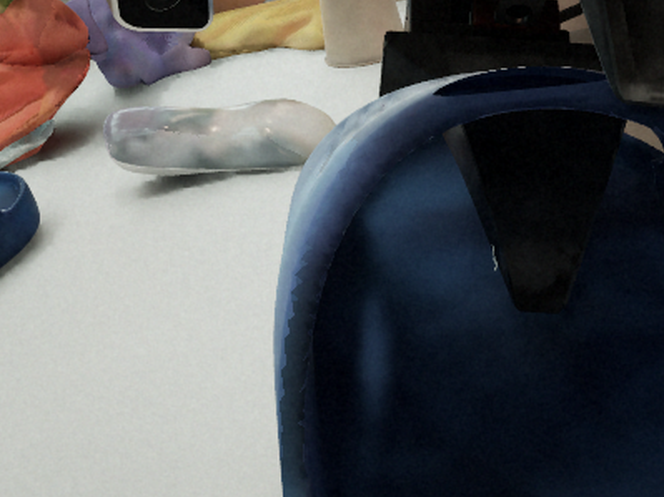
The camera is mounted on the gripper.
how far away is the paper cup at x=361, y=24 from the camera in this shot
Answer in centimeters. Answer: The paper cup at x=361, y=24 lies at roughly 76.4 cm from the camera.
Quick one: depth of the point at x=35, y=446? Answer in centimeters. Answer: The point at x=35, y=446 sits 38.4 cm from the camera.
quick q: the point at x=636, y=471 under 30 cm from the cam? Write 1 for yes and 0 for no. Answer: 1
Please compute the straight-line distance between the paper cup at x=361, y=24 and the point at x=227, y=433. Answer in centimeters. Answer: Going straight from the paper cup at x=361, y=24 to the point at x=227, y=433 covers 48.2 cm.
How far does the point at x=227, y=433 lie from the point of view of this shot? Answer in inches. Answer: The camera is separated from the point at x=227, y=433 by 14.2 in.
